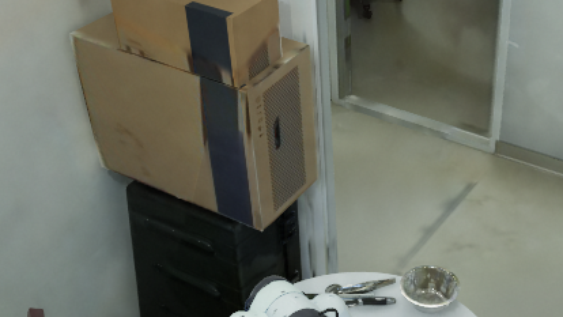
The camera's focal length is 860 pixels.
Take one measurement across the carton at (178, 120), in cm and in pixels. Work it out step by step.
Physical size ~ 80.3 cm
Edge pixels: (87, 107), (315, 140)
Size in the image = sqrt((315 - 87)**2 + (140 - 107)**2) = 230 px
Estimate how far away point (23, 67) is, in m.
2.756
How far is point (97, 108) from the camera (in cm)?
297.7
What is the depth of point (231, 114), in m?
2.627
